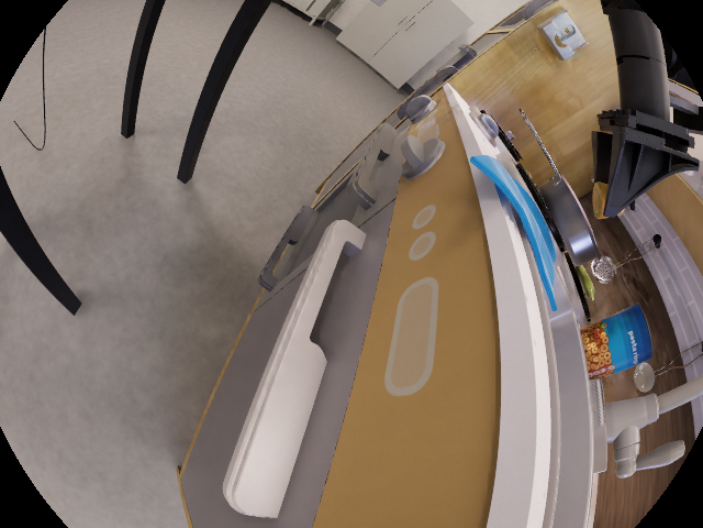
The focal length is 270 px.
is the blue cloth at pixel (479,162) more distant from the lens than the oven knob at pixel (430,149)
Nope
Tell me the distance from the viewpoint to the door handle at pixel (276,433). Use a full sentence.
The picture puts the door handle at pixel (276,433) at a depth of 126 mm.
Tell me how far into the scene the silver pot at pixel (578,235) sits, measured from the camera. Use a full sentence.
In camera coordinates, the silver pot at pixel (578,235) has a depth of 170 mm.
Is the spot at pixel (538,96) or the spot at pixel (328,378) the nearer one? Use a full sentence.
Depth-wise, of the spot at pixel (538,96) and the spot at pixel (328,378), the nearer is the spot at pixel (328,378).
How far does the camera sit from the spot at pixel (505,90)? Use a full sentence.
The distance between the camera and the spot at pixel (505,90) comes out to 351 mm.
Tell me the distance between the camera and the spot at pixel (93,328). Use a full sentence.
Looking through the camera, the spot at pixel (93,328) is about 359 mm away.
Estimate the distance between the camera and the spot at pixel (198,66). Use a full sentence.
The picture puts the spot at pixel (198,66) at a depth of 829 mm.
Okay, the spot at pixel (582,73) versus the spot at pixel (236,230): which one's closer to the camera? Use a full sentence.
In the comparison between the spot at pixel (582,73) and the spot at pixel (236,230), the closer to the camera is the spot at pixel (582,73).
